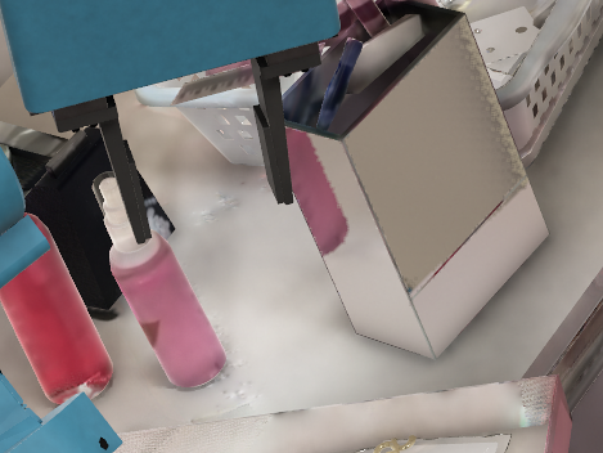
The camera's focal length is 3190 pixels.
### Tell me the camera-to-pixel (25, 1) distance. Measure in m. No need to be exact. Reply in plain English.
It's roughly 1.3m from the lens.

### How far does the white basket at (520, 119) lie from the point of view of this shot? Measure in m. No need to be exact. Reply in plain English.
The white basket at (520, 119) sits about 1.7m away.

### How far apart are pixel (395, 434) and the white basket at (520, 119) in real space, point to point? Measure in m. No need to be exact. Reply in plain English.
I'd say 0.2m.

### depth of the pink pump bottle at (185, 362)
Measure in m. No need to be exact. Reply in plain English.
Around 1.7m.

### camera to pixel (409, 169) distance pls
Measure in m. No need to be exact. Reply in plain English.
Depth: 1.6m.

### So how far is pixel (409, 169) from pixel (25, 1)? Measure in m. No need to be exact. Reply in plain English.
Just about 0.3m.

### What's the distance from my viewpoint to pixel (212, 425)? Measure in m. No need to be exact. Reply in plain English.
Pixel (212, 425) sits about 1.6m away.

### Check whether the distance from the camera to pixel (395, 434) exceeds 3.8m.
no

